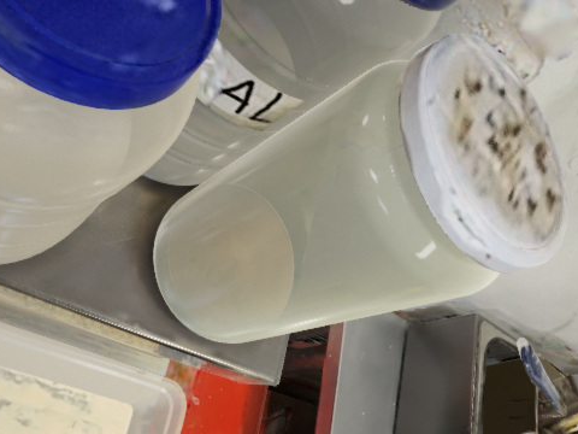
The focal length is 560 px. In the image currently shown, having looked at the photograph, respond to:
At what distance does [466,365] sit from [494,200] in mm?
767

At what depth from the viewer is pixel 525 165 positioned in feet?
0.628

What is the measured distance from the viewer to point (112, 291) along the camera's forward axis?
0.954 feet

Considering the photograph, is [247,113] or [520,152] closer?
[520,152]

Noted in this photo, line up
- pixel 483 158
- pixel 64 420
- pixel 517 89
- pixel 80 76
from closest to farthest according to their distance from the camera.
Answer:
pixel 80 76 → pixel 483 158 → pixel 517 89 → pixel 64 420

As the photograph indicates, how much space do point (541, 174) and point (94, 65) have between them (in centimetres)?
15.2

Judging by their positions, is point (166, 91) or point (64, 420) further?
point (64, 420)

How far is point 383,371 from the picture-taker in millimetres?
950

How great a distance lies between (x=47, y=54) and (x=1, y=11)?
12 mm

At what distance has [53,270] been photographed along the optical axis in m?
0.276

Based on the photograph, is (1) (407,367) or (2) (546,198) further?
(1) (407,367)

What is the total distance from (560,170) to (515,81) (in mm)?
38

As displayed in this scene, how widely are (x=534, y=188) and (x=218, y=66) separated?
128 millimetres

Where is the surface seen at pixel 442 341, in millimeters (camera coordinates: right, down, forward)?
(259, 210, 929)

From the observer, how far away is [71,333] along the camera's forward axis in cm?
60.9

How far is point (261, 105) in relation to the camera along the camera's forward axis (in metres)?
0.236

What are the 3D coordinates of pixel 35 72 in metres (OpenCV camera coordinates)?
(-0.059, -0.034, 0.134)

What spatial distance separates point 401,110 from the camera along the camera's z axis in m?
0.169

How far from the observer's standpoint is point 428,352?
94.3cm

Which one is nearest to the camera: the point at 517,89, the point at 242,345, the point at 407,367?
the point at 517,89

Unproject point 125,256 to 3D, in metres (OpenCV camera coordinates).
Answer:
(-0.086, 0.021, 0.300)

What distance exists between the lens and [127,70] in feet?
0.458

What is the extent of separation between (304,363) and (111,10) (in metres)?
1.023
